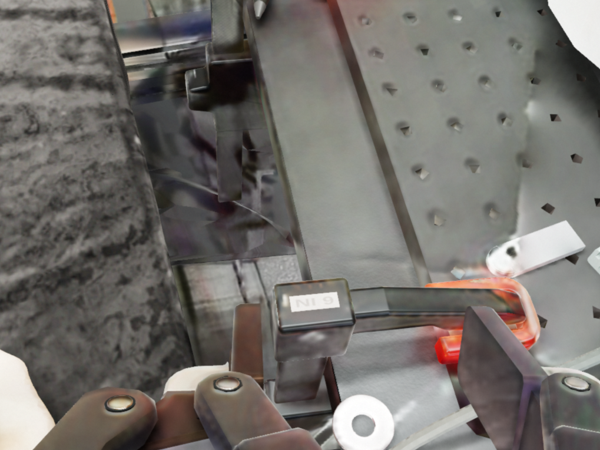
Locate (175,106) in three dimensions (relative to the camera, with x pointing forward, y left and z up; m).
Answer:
(1.532, 0.288, 0.275)

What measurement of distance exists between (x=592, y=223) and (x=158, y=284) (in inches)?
7.51

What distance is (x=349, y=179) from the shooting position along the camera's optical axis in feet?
0.995

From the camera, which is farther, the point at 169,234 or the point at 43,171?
the point at 169,234

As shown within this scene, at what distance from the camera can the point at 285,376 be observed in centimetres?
26.3

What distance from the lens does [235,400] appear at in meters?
0.114

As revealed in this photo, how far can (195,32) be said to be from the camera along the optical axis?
59.59 inches

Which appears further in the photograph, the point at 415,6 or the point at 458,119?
the point at 415,6

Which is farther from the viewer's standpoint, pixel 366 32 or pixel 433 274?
pixel 366 32

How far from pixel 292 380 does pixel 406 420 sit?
0.050 m

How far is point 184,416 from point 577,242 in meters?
0.209

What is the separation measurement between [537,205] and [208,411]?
0.715ft

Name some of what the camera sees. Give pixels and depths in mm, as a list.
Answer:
- washer (384,419): 240 mm

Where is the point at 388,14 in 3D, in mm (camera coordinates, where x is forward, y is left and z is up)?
(352, -47, 112)

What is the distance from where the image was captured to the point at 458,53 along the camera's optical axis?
340 mm

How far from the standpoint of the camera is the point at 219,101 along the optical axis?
42.8 cm

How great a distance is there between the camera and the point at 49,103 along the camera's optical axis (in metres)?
0.341

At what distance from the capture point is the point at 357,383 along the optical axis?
9.82 inches
